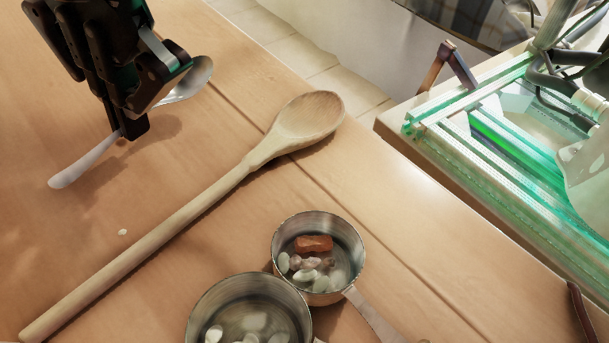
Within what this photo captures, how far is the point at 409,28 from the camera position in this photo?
157.6 centimetres

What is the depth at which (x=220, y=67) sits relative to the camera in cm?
43.6

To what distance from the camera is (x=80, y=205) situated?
1.036 feet

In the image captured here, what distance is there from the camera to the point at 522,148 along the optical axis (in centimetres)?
53.5

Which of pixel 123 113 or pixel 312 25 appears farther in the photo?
pixel 312 25

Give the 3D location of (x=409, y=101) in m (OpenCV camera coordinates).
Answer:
(0.160, -0.107, 0.641)

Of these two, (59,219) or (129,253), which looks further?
(59,219)

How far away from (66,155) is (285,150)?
181 mm

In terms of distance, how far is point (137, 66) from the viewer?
25.2 cm

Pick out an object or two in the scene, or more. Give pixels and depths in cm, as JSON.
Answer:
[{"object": "orange sweet", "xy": [309, 240], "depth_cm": 29.6}, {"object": "wooden spoon", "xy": [319, 109], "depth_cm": 39.2}, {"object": "seed", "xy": [312, 274], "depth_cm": 28.5}]

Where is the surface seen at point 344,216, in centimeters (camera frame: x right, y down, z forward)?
(3.1, 3.5, 32.6)

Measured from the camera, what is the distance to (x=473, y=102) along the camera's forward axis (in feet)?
1.946

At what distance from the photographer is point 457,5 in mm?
1354

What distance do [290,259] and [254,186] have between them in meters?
0.076

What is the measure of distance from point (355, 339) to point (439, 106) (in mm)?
412

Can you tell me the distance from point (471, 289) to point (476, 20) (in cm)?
125.7

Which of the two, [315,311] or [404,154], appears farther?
[404,154]

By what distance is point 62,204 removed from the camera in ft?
1.034
